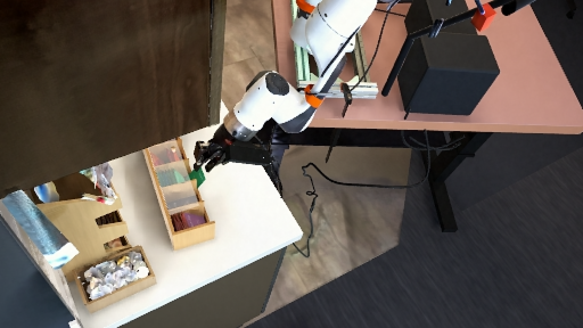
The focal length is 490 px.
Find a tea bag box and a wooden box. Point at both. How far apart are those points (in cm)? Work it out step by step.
Tea bag box: pixel (163, 162), depth ~ 121.4 cm
Wooden box: pixel (132, 288), depth ~ 119.2 cm
Difference in the image plane ~ 31.3 cm
Depth difference = 121.4 - 119.2 = 2.2 cm
Total distance = sqrt(difference in the image plane**2 + depth difference**2) = sqrt(31.3**2 + 2.2**2) = 31.4 cm
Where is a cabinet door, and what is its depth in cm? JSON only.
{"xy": [216, 72], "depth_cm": 69.6}
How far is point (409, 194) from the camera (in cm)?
256.8
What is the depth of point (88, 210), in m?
1.005
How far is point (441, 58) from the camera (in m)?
1.458
